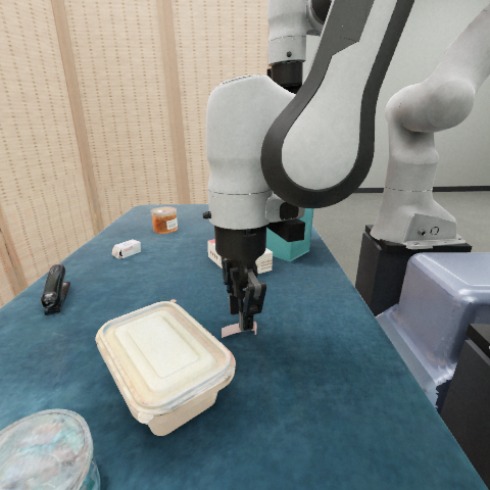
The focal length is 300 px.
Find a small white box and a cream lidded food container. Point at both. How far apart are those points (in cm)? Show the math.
Small white box: pixel (130, 246), depth ≈ 80.9 cm
Cream lidded food container: pixel (182, 415), depth ≈ 33.8 cm
Offset in the image plane ≈ 27.6 cm
Depth offset = 80.9 - 33.8 = 47.1 cm
Distance = sqrt(offset in the image plane^2 + depth offset^2) = sqrt(27.6^2 + 47.1^2) = 54.6 cm
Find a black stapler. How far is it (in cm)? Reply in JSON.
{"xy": [59, 294], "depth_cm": 57.3}
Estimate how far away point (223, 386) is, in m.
0.34
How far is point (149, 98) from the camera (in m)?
1.47
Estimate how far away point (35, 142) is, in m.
1.27
